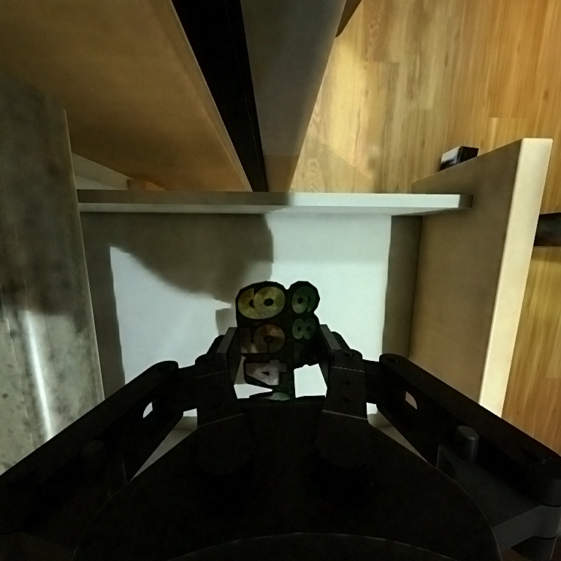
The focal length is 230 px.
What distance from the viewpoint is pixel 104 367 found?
24.4cm

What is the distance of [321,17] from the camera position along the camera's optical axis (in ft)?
0.411

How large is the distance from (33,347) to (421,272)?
282mm

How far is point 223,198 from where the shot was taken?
16.5 cm

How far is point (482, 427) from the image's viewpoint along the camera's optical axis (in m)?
0.066

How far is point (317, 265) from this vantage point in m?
0.232

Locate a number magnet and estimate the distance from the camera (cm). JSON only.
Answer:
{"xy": [283, 320], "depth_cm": 14.5}

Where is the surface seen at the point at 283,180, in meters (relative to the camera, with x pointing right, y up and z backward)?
(0.007, 0.207, -0.484)

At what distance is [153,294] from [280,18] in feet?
0.741

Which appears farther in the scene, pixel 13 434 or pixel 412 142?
pixel 412 142

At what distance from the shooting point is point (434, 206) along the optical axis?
0.170 metres

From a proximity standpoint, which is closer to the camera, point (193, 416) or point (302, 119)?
point (302, 119)

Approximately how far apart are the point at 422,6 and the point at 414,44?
11.4cm

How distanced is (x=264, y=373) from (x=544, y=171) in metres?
0.209

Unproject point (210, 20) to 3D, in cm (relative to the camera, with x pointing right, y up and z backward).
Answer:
(-4.0, 14.6, -13.2)

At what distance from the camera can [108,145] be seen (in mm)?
171

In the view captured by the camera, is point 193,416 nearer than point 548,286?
Yes

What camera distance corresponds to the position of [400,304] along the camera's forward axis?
24.1 cm
